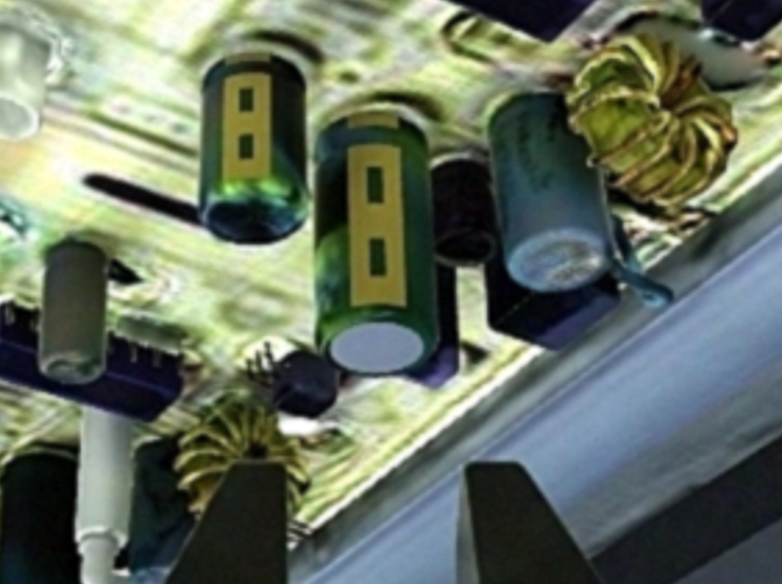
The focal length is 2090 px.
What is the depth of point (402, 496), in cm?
21.4
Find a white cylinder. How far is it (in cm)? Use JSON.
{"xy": [101, 435], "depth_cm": 20.0}
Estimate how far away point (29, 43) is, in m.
0.160
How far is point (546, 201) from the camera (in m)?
0.160
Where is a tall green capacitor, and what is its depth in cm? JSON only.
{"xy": [388, 307], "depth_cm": 15.7}
